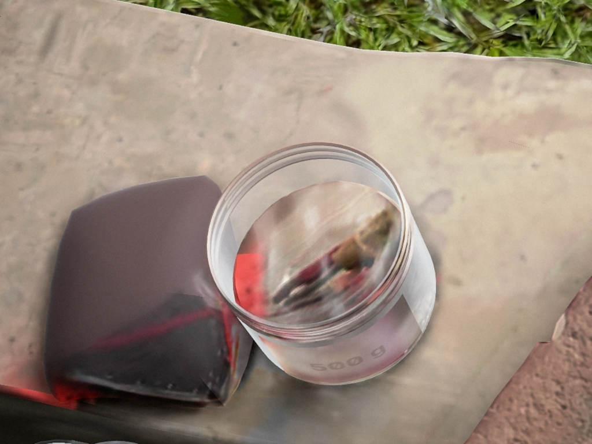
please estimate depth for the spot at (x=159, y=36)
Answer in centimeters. 109.5
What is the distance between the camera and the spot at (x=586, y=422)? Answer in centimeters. 86.5
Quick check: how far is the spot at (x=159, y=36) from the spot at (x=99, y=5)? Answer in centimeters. 5.3
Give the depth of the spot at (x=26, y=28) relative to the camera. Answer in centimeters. 112.6
